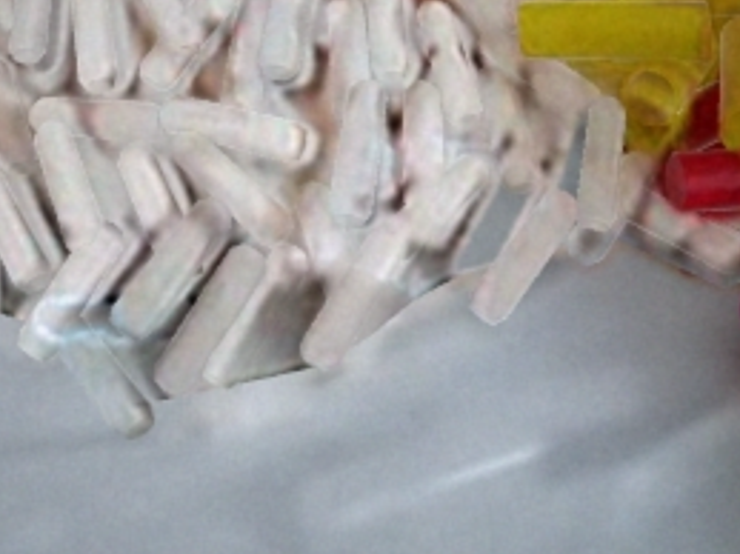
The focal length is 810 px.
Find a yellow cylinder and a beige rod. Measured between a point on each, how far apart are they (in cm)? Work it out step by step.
Yellow cylinder: at (684, 41), depth ≈ 15.4 cm
Beige rod: at (158, 289), depth ≈ 15.5 cm
Gap across the image ≈ 12.5 cm
Depth gap = 15.5 − 15.4 = 0.1 cm
Straight-line distance = √(gap across the image² + depth gap²) = √(12.5² + 0.1²) = 12.5 cm
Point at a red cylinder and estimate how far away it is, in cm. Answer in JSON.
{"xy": [690, 187], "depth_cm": 15.8}
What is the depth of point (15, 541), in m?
0.149
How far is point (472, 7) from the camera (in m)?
0.185
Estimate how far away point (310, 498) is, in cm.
15.2
